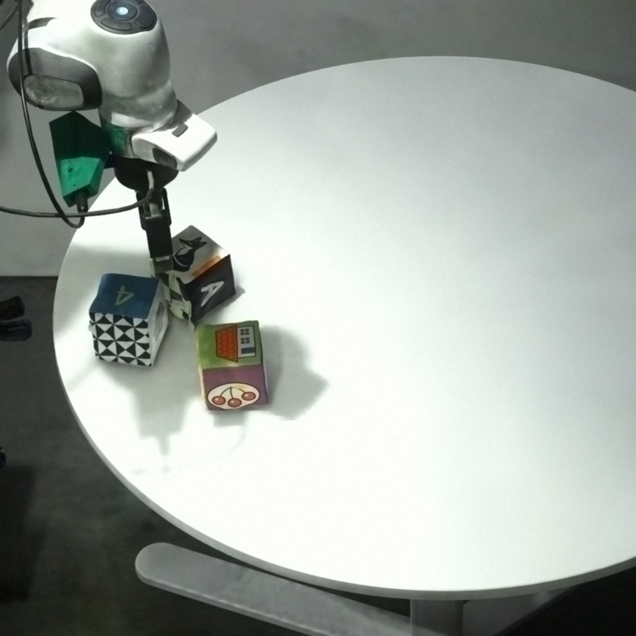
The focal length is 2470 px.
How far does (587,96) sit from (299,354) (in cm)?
64.6

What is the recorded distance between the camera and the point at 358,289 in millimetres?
3192

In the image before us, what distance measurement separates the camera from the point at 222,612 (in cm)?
375.4

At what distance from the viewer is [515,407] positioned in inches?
119.30

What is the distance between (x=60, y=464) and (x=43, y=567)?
0.715 feet

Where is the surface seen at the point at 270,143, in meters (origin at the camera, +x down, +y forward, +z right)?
(-0.240, 3.411, -0.066)

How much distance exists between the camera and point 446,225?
3278 millimetres

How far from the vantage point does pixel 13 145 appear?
4101 mm

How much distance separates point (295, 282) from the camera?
10.516ft

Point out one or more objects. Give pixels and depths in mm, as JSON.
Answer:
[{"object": "multicoloured toy cube", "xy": [243, 372], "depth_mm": 2991}, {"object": "patterned toy cube", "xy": [131, 319], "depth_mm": 3048}]

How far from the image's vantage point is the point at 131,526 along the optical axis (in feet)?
12.753

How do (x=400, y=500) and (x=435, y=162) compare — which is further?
(x=435, y=162)

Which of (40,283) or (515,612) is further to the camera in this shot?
(40,283)

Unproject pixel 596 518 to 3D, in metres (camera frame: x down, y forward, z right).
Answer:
(0.235, 2.894, 0.326)

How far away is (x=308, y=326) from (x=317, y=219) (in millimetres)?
206

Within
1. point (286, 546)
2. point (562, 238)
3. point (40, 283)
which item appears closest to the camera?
point (286, 546)

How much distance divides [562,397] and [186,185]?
0.635m

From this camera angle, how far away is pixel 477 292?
125.27 inches
